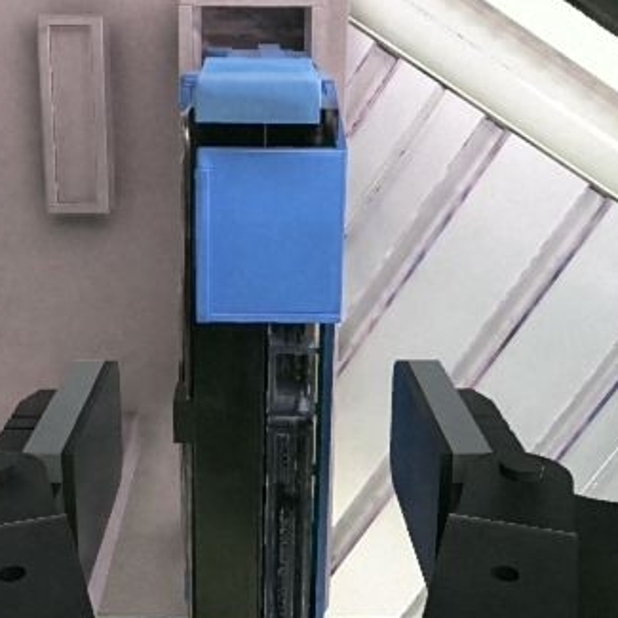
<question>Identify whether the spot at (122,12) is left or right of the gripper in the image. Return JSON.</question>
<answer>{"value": "left"}</answer>
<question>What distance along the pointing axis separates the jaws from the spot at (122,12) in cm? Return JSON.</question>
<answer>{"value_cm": 14.7}</answer>
